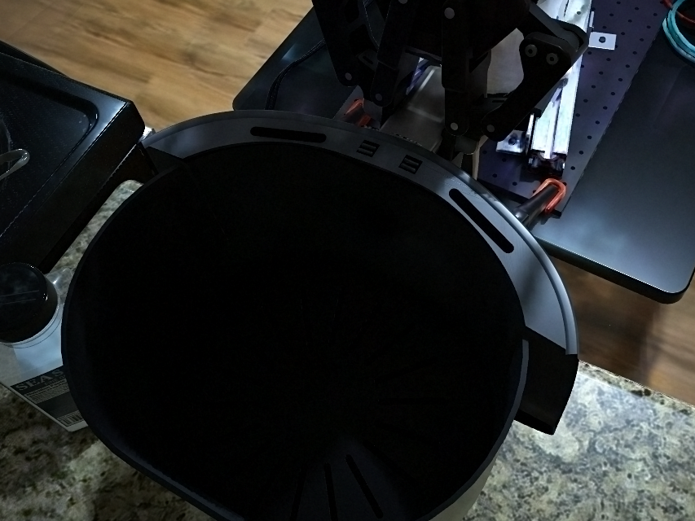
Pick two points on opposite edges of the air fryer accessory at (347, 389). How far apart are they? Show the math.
Real size ≈ 19.7 cm
Edges: (158, 389), (490, 389)
Apparent size = 490 − 158 = 332 px
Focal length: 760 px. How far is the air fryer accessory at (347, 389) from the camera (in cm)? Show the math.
Distance = focal length × real size ÷ apparent size = 760 × 19.7 ÷ 332 = 45.1 cm
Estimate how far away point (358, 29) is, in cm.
39.2
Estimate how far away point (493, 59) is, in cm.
84.2
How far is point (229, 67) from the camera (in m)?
2.117
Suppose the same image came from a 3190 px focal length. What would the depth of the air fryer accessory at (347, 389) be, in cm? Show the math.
Distance = focal length × real size ÷ apparent size = 3190 × 19.7 ÷ 332 = 189.3 cm
